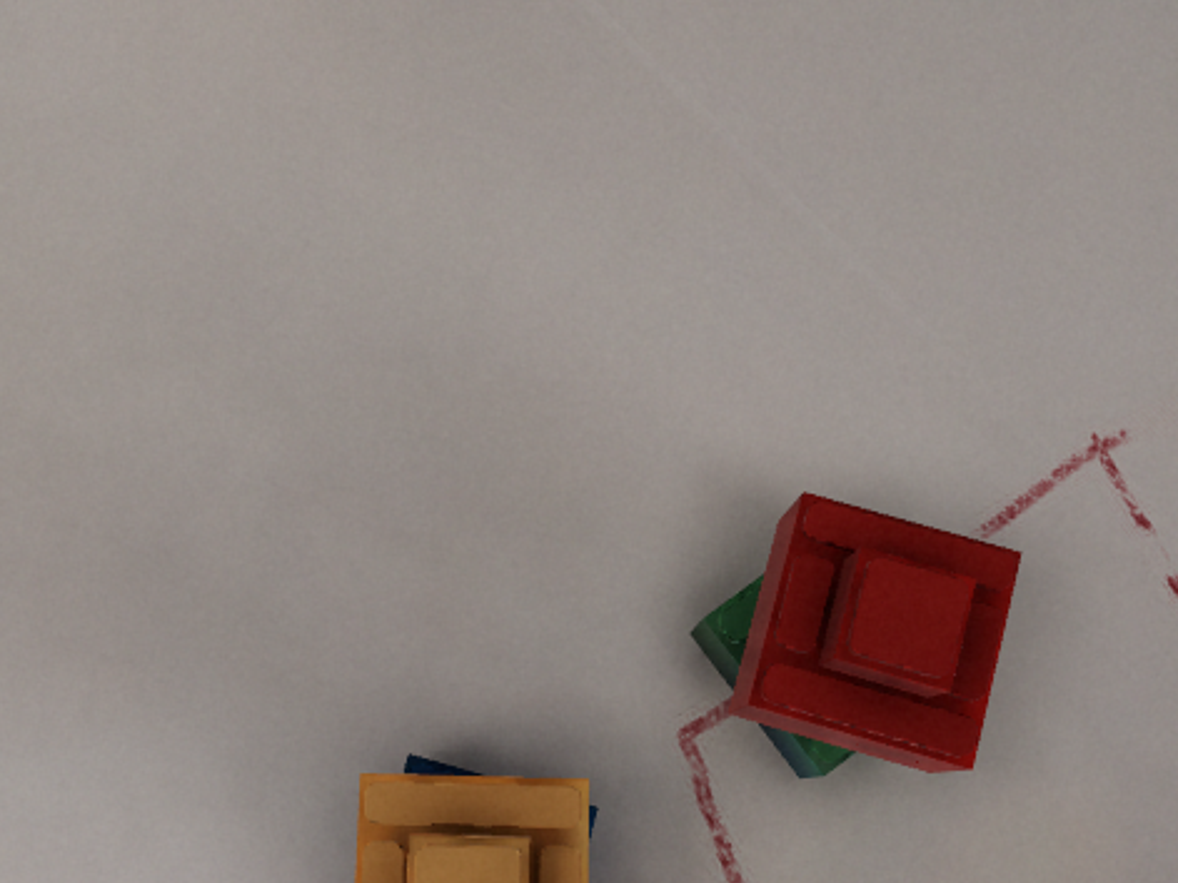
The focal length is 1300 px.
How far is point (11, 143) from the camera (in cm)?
25.4
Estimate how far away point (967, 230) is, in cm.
24.7
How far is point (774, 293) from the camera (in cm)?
24.5
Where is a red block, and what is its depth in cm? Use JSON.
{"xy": [842, 664], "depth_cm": 17.5}
